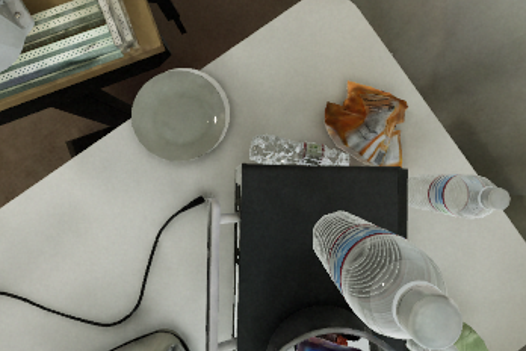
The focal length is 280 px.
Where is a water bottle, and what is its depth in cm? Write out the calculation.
Location: (442, 186)
Edge pixels: (451, 174), (451, 214)
Apparent span = 214 - 174 = 40 px
Actual span ~ 5.8 cm
Distance = focal length * actual span / apparent span = 280 * 5.8 / 40 = 40.6 cm
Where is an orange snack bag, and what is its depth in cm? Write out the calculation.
Location: (348, 123)
Edge pixels: (325, 119), (395, 127)
Apparent span = sqrt((395 - 325)**2 + (127 - 119)**2) = 70 px
Actual span ~ 12.3 cm
Distance = focal length * actual span / apparent span = 280 * 12.3 / 70 = 49.2 cm
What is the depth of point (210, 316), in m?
0.324
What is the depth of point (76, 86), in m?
0.656
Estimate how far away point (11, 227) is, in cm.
52.7
